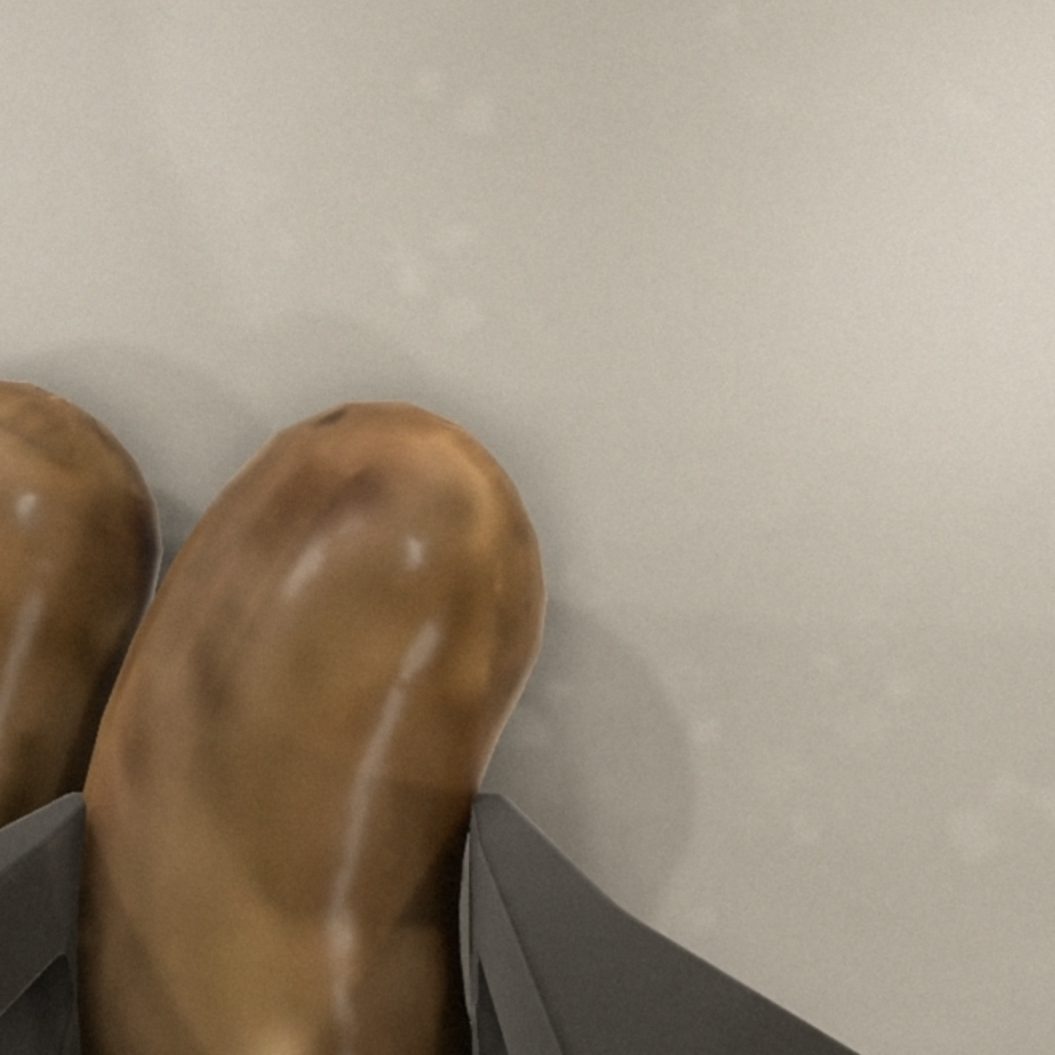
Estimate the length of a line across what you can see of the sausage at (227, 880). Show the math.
True span ≈ 3.1 cm
Edges: (80, 871), (460, 896)
Apparent span = √((460 − 80)² + (896 − 871)²) = 381 px
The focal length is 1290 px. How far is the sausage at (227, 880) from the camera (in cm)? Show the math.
Depth = focal length × true span ÷ apparent span = 1290 × 3.1 ÷ 381 = 10.5 cm
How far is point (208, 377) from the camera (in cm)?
14.8
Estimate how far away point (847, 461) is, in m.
0.146
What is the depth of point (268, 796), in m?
0.097
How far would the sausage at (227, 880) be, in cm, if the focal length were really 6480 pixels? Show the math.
Depth = focal length × true span ÷ apparent span = 6480 × 3.1 ÷ 381 = 52.7 cm
